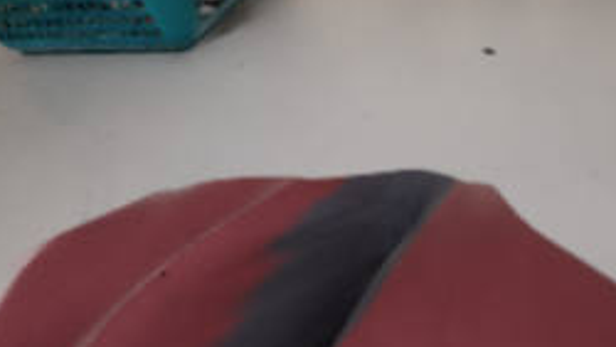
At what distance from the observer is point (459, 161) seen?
19.2cm

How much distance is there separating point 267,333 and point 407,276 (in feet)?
0.069

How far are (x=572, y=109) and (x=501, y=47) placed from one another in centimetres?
8.8

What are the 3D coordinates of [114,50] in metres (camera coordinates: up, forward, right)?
(0.113, 0.360, -0.171)

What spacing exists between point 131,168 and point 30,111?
13.0 centimetres

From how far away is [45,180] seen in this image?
0.234 meters

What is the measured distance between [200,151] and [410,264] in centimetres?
20.5

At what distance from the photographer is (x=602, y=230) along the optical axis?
0.487 feet

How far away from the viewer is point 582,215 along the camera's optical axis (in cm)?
15.5

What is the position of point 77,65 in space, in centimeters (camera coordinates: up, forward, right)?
(9.7, 35.4, -20.0)

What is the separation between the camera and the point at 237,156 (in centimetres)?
22.4

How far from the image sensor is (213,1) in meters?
0.327

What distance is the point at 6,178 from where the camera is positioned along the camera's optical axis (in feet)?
0.791

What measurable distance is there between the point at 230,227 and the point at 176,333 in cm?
1.4

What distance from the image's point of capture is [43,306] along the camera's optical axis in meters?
0.055

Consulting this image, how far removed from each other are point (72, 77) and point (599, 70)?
16.03 inches

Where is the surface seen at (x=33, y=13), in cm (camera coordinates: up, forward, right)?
(13.2, 32.9, -22.0)

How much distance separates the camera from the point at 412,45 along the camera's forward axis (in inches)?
11.64
